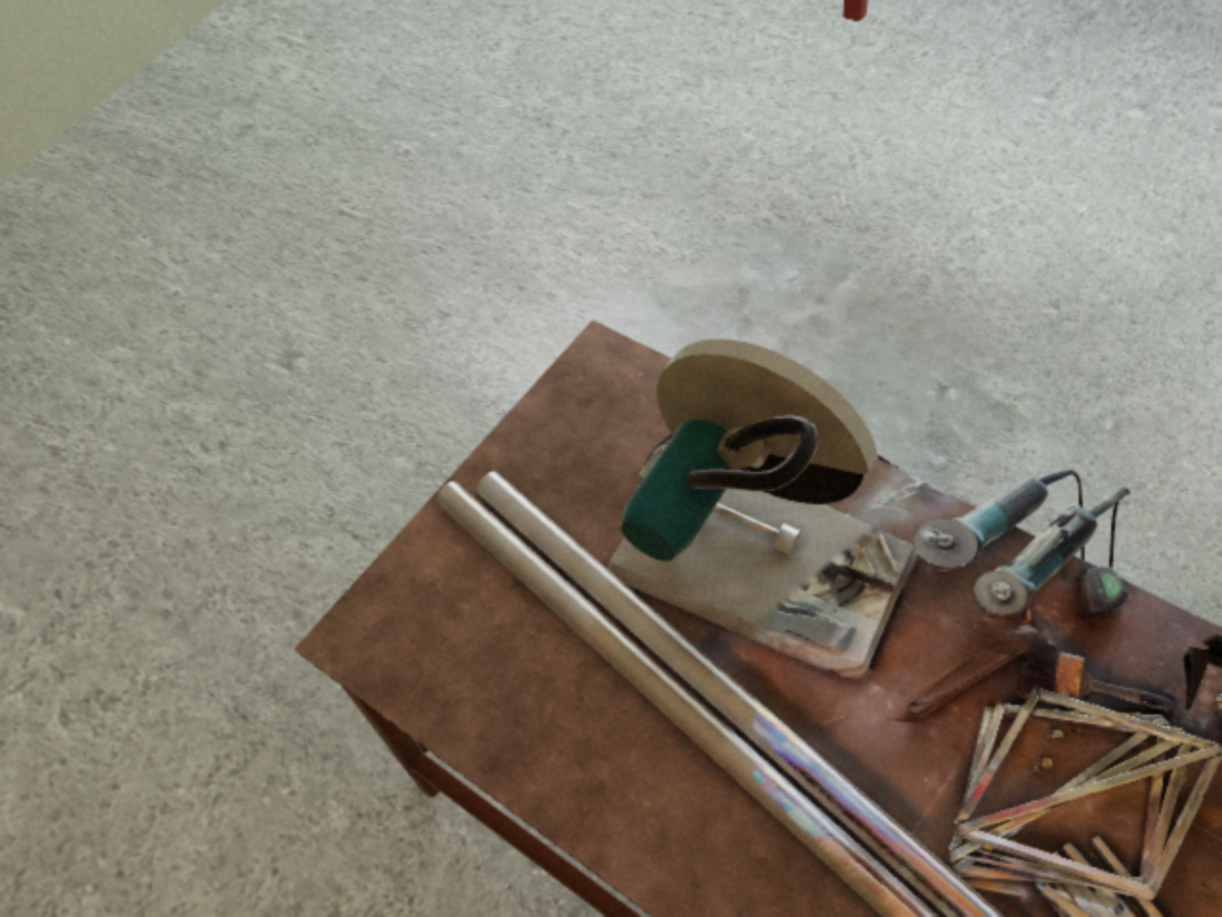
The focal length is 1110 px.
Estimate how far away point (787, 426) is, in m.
1.494
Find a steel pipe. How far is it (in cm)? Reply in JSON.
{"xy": [558, 591], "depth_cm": 183.5}
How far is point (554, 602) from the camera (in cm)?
183.3
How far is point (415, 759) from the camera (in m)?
2.305
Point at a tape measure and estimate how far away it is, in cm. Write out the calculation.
Pixel: (1100, 597)
Edges: (1096, 567), (1110, 614)
Span in pixels = √((1110 − 1096)² + (614 − 567)²) = 49 px
Actual span ≈ 7.7 cm
Depth = focal length × actual span ÷ span in pixels = 1110 × 7.7 ÷ 49 = 174.4 cm
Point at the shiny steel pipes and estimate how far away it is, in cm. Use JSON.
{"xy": [548, 541], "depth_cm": 189.9}
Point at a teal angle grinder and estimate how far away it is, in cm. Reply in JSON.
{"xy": [938, 549], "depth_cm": 178.5}
